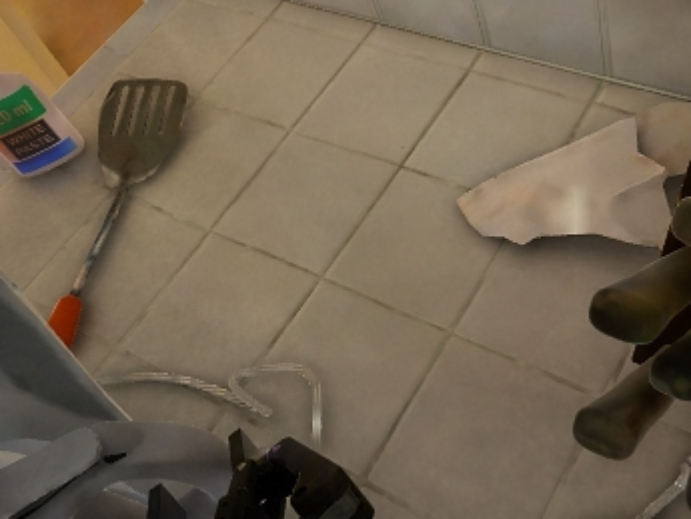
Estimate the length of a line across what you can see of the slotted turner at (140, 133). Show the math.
Real size ≈ 6.9 cm
Edge pixels: (98, 133), (179, 133)
Size in pixels = 179 - 98 = 81 px
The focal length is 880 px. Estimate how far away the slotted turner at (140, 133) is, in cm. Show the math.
Distance from the camera = focal length * real size / size in pixels = 880 * 6.9 / 81 = 75.0 cm
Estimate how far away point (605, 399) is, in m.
0.308
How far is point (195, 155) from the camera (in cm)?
74.2
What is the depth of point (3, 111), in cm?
71.1
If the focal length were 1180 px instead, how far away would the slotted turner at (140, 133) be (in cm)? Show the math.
Distance from the camera = focal length * real size / size in pixels = 1180 * 6.9 / 81 = 100.5 cm
